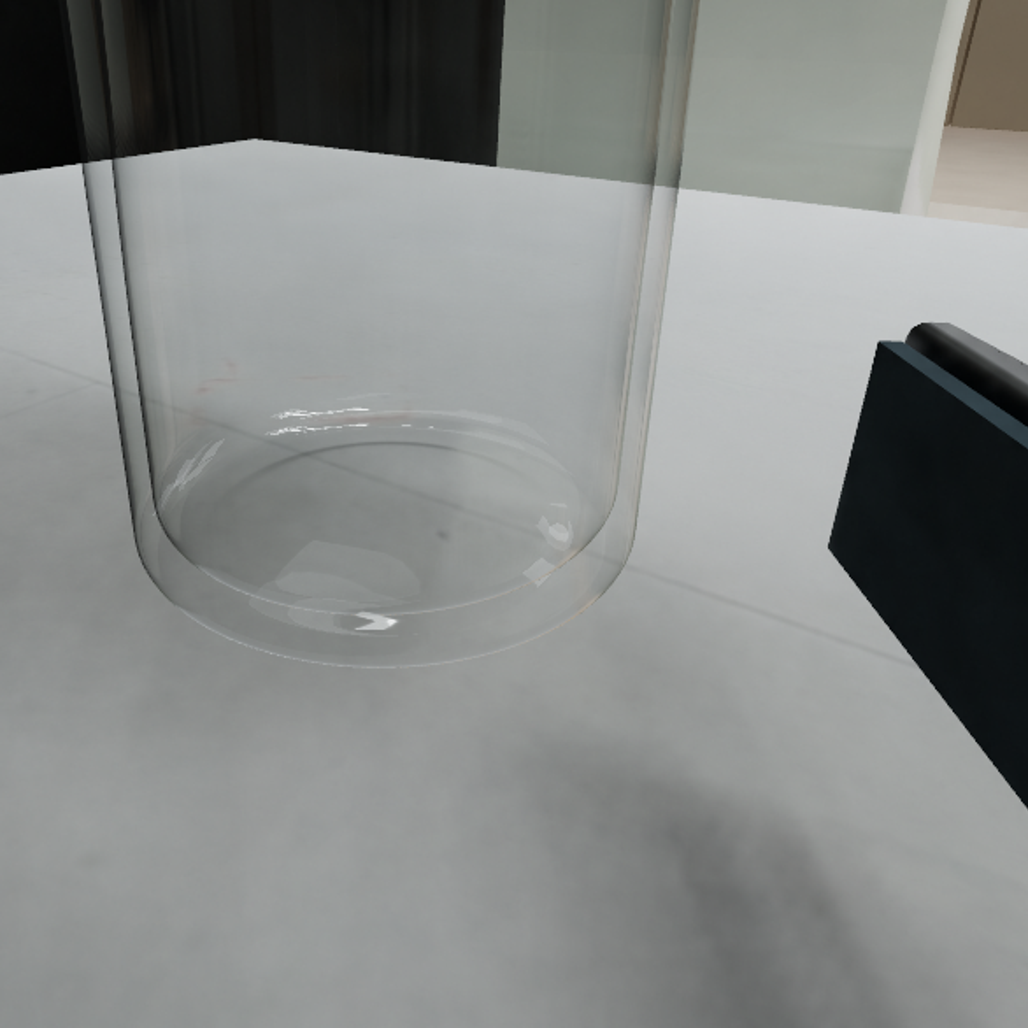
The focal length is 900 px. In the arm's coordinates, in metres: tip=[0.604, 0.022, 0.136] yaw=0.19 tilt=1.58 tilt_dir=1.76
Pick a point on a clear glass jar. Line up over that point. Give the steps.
Clear glass jar: at (358, 225)
Spot straight below the gripper: (396, 777)
Gap right in the picture ≈ -0.003 m
Gap up in the picture ≈ 0.015 m
Picture right, in the arm's axes = (cos(yaw), sin(yaw)) = (cos(0.19), sin(0.19)) = (0.982, 0.189)
Picture up, in the arm's axes = (-sin(yaw), cos(yaw)) = (-0.189, 0.982)
Move = gap right · picture right + gap up · picture up = -0.003 · (0.982, 0.189) + 0.015 · (-0.189, 0.982) = (-0.006, 0.014) m
Target = tip + move = (0.604, 0.022) + (-0.006, 0.014) = (0.598, 0.036) m
Length of the move = √((-0.006)² + 0.014²) = 0.015 m
Lined up before the move (within 0.02 m)? 0.015 < 0.02, so yes
